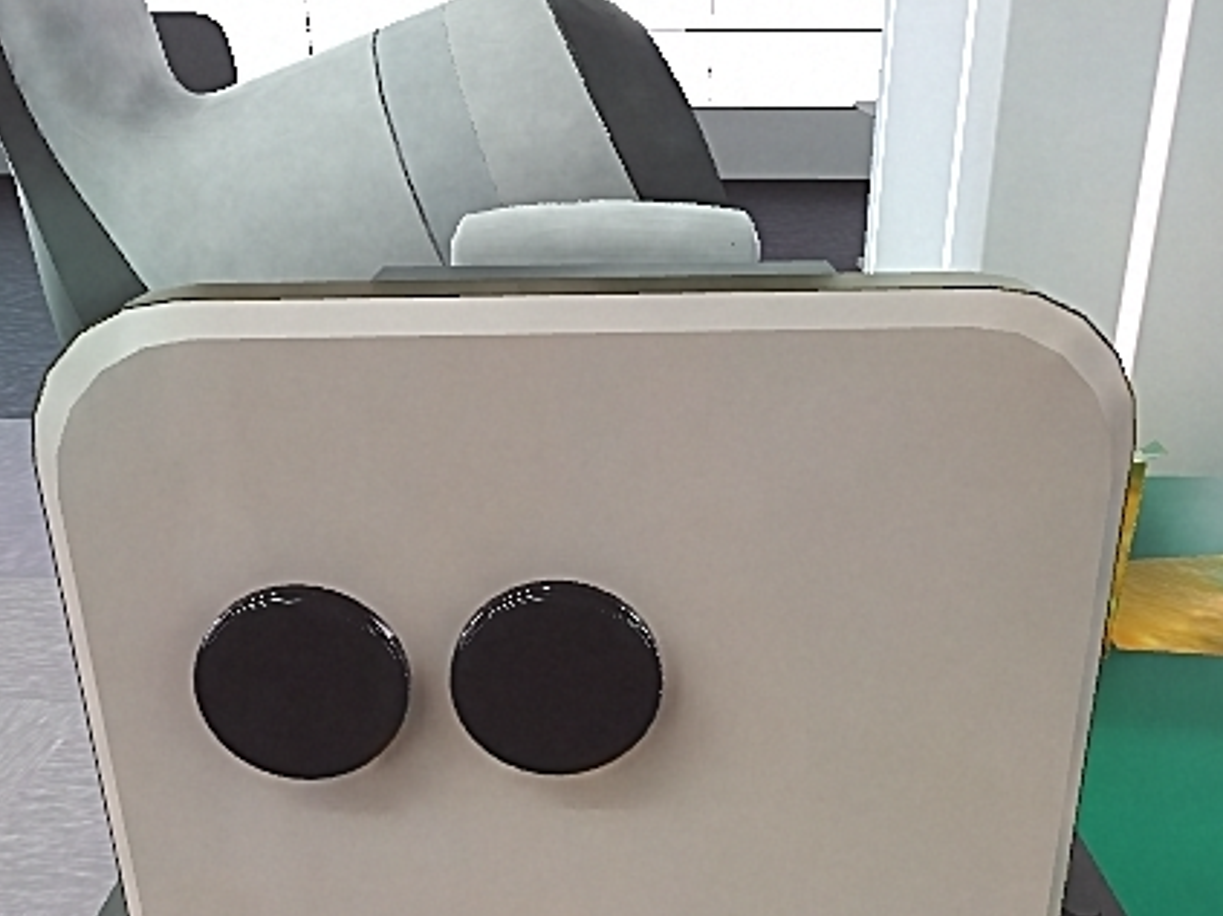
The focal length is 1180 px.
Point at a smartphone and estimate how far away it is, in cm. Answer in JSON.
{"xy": [715, 784], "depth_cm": 8.8}
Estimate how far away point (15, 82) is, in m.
0.282
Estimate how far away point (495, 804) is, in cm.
8.8
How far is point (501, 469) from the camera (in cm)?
7.9
